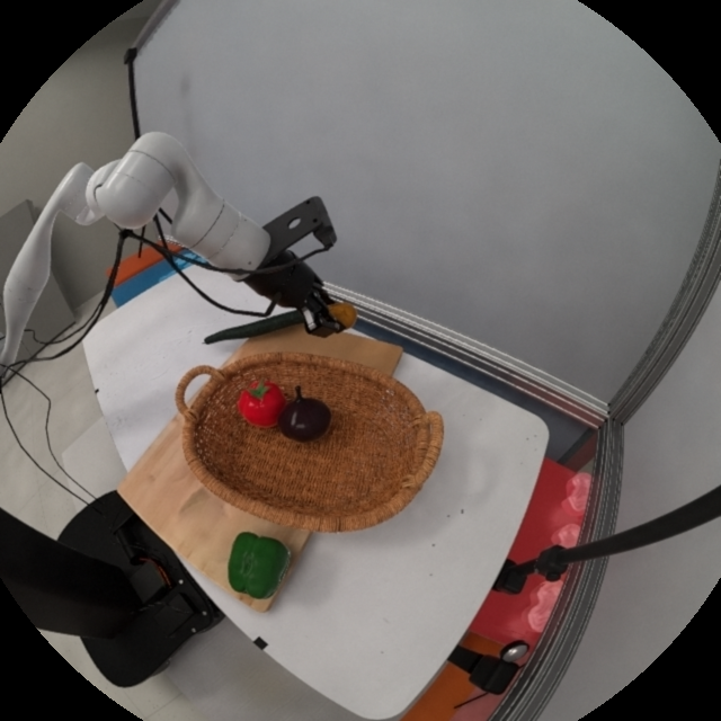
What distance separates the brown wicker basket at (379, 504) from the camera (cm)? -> Around 35.3 cm
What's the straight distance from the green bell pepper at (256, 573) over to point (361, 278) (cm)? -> Around 82.1 cm
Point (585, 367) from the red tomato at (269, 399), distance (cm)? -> Around 72.4 cm
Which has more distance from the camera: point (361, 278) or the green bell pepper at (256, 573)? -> Point (361, 278)
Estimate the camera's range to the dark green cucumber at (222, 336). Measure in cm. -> Around 64.0 cm
